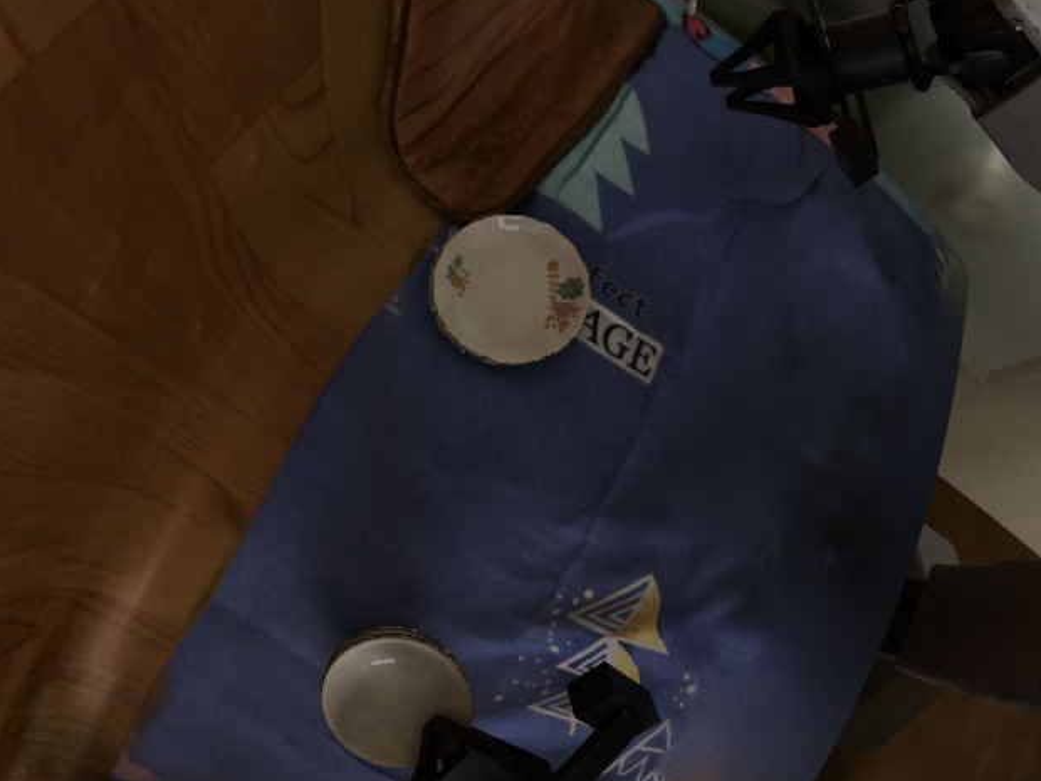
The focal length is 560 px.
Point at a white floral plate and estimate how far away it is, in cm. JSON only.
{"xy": [526, 288], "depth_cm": 41.8}
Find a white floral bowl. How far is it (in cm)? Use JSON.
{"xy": [373, 702], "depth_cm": 29.0}
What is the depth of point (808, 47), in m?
0.368
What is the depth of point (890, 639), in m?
0.614
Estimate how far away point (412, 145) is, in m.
0.415
